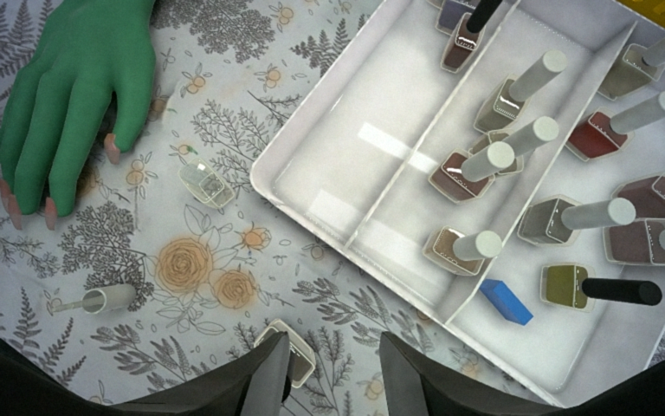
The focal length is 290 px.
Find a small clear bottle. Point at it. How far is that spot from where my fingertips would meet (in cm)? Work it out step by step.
Where the fingertips would meet: at (332, 326), depth ≈ 12.0 cm
Small clear bottle: at (206, 177), depth ≈ 18.7 cm
Ahead = object depth - fingertip depth = 18.7 - 12.0 = 6.7 cm
Right of the fingertips ≈ -8.2 cm
Down from the fingertips ≈ -6.9 cm
Distance = √(ahead² + right² + down²) = √(6.7² + (-8.2)² + (-6.9)²) = 12.6 cm
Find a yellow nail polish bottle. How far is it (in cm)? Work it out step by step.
Position in the image: (552, 284)
Edges: (568, 261), (568, 309)
Span in pixels = 309 - 261 = 48 px
Physical span ≈ 3.0 cm
Distance from the camera = focal length · physical span / span in pixels = 290 · 3.0 / 48 = 18.1 cm
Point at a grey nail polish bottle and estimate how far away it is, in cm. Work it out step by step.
Position in the image: (539, 225)
Edges: (547, 246), (552, 196)
Span in pixels = √((552 - 547)² + (246 - 196)²) = 50 px
Physical span ≈ 3.5 cm
Distance from the camera = focal length · physical span / span in pixels = 290 · 3.5 / 50 = 20.3 cm
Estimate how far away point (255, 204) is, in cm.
22.0
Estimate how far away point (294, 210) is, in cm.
21.6
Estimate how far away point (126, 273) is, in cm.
20.9
